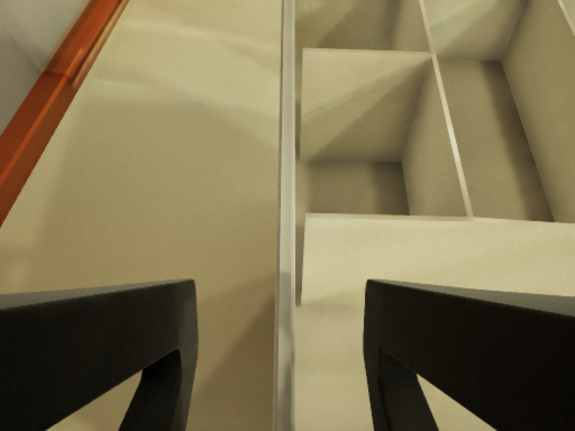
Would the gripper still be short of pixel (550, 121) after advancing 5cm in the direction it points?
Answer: yes
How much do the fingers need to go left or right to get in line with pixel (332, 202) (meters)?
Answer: right: 0.018m
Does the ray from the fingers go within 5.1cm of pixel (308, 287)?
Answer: yes
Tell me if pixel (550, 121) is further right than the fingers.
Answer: yes
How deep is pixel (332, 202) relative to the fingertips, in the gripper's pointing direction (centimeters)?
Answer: 10.7cm
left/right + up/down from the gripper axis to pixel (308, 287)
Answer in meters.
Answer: right: 0.008m; down: 0.024m
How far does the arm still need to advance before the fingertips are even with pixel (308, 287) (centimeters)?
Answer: 6.4cm
